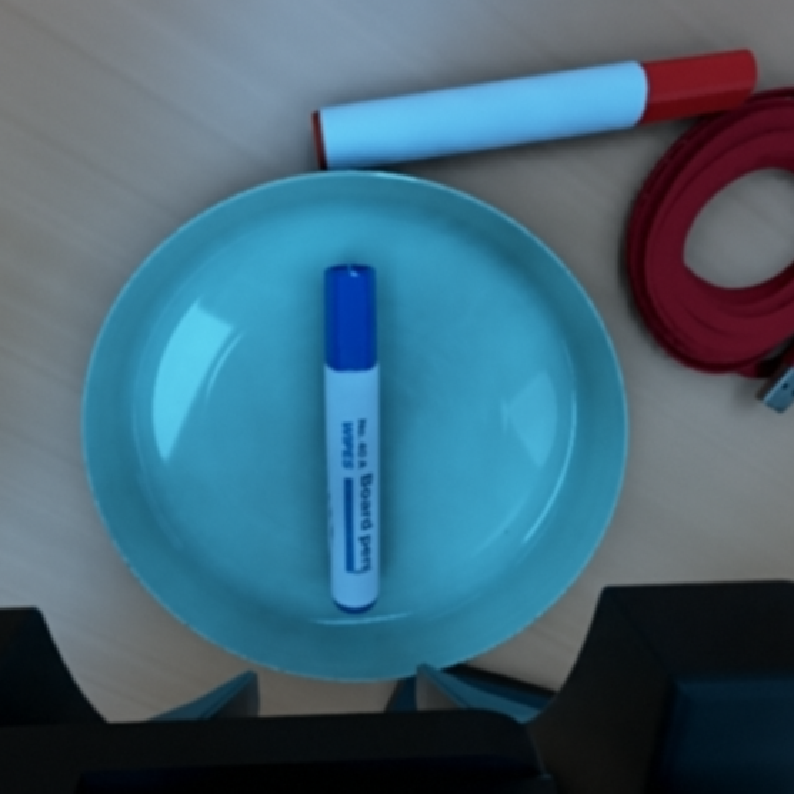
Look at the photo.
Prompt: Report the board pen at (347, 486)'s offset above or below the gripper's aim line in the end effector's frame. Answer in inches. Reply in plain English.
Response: The up/down offset of the board pen at (347, 486) from the tool axis, in the gripper's own frame, is 1 inch up.

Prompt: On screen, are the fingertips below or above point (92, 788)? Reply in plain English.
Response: The fingertips appear above point (92, 788) in the image.

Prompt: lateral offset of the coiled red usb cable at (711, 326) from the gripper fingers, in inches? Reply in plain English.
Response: Lining my fingers up with the coiled red usb cable at (711, 326) takes a sideways move of 5 inches right.

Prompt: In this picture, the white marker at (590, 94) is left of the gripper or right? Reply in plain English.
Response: In this image, the white marker at (590, 94) sits on the gripper's right.

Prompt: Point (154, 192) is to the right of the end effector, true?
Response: no

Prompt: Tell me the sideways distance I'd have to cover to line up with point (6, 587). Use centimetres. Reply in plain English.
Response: Compared with the fingertips, point (6, 587) sits off to the side by 13 centimetres left.

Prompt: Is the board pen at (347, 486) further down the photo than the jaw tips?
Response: No.

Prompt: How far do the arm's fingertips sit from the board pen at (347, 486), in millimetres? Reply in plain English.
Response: The separation between the fingertips and the board pen at (347, 486) measures 56 millimetres.

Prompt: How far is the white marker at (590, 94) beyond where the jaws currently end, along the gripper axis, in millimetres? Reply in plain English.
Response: Ignoring sideways offset, the white marker at (590, 94) is ahead of the fingertips along the gripper's axis by 57 millimetres.

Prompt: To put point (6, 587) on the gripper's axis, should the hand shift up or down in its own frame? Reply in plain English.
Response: For pointing at point (6, 587), the required vertical shift in the end effector's frame is down.

